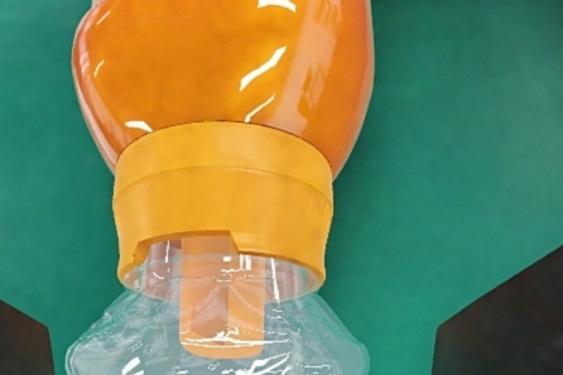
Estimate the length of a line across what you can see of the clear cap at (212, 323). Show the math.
Physical size ~ 5.2 cm
Edge pixels: (93, 323), (343, 323)
Size in the image = 343 - 93 = 250 px
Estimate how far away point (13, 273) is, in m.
0.185
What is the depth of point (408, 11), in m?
0.173
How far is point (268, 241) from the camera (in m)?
0.099
